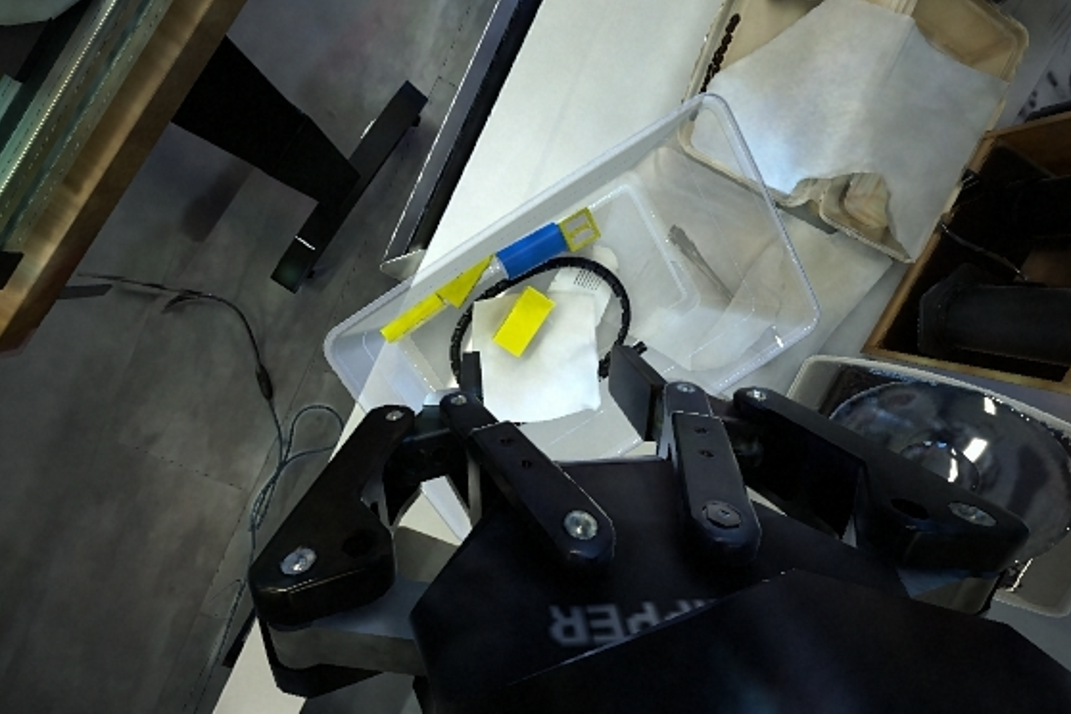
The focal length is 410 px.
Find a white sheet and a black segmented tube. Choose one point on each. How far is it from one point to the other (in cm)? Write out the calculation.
White sheet: at (880, 73), depth ≈ 35.7 cm
Black segmented tube: at (609, 279), depth ≈ 39.1 cm
Gap in the image plane ≈ 28.6 cm
Depth gap = 39.1 - 35.7 = 3.4 cm
Total distance = √(gap in the image plane² + depth gap²) = √(28.6² + 3.4²) = 28.8 cm
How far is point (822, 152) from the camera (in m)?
0.37
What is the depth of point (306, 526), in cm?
7.7
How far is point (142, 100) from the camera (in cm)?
33.4
